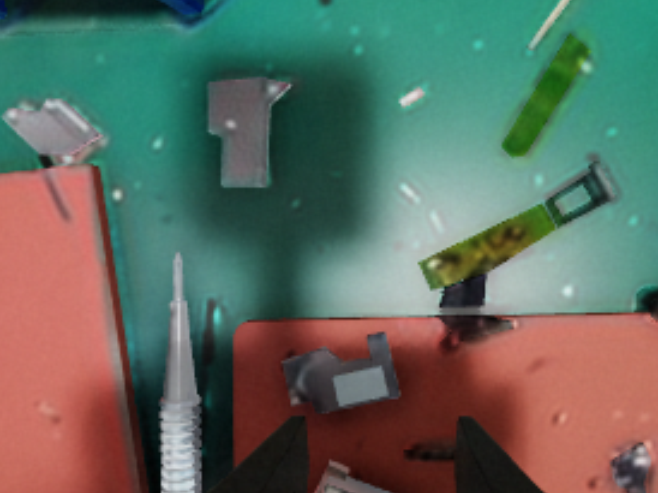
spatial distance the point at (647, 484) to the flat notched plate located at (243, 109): 16.1 cm.
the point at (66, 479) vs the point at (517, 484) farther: The point at (66, 479).
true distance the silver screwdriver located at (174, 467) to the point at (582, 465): 11.7 cm.
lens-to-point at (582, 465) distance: 14.9 cm.
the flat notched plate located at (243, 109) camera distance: 16.5 cm.
